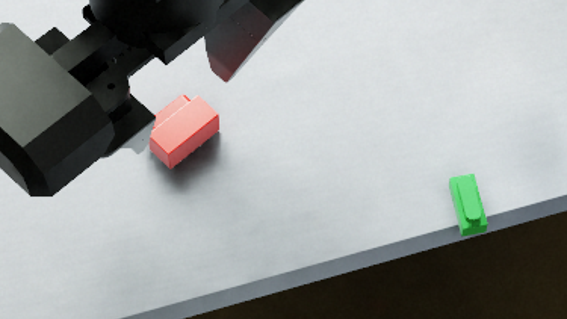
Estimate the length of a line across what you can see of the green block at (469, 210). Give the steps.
Actual span ≈ 3.0 cm
Edges: (460, 175), (475, 234)
Span in pixels = √((475 − 460)² + (234 − 175)²) = 61 px
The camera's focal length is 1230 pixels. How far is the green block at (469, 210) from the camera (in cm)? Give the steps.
Distance from the camera = focal length × actual span / span in pixels = 1230 × 3.0 / 61 = 60.5 cm
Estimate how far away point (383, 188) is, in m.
0.613
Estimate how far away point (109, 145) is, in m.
0.494
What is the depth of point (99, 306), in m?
0.568
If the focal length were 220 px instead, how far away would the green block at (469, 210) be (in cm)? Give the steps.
Distance from the camera = focal length × actual span / span in pixels = 220 × 3.0 / 61 = 10.8 cm
